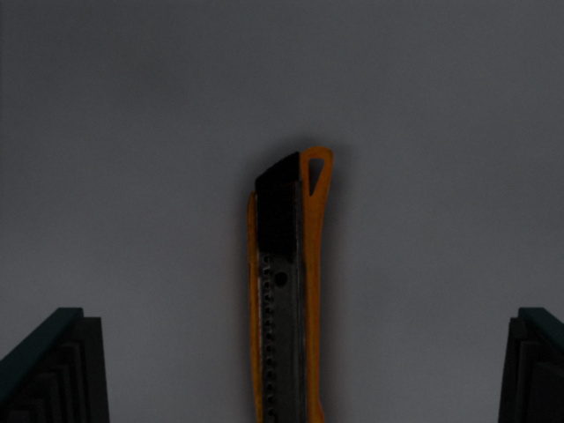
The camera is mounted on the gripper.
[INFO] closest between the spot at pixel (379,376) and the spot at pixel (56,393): The spot at pixel (56,393).
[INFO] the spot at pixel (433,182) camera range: 9.2 inches.
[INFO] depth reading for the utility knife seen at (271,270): 9.0 inches.
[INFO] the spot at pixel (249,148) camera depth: 9.5 inches.
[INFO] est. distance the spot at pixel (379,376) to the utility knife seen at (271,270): 2.6 inches.
